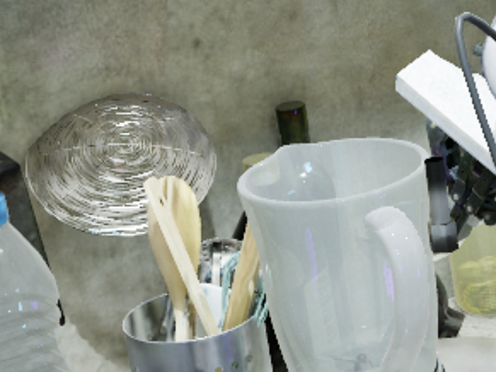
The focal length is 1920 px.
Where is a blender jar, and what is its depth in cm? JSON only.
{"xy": [328, 267], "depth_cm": 139.2}
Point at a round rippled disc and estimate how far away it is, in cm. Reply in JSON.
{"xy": [31, 164], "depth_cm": 173.0}
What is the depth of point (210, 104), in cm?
184.2
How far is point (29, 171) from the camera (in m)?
1.73
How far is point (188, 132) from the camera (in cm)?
174.8
